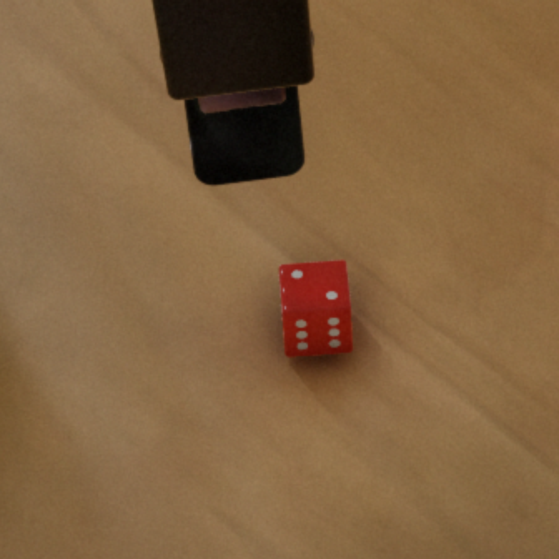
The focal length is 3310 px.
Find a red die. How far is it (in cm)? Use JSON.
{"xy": [305, 308], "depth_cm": 72.9}
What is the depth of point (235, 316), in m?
0.750
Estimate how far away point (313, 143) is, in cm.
78.7
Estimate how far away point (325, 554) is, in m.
0.702
